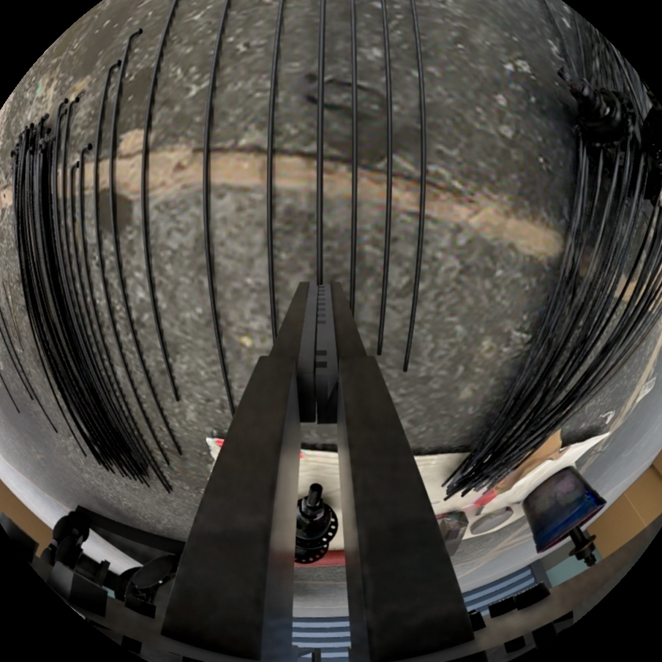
The camera depth at the black hub at pixel (311, 519) is 14.1 centimetres.
The camera depth at the black spokes at pixel (576, 311) is 9.0 centimetres.
The camera depth at the spot at pixel (91, 404) is 12.9 centimetres.
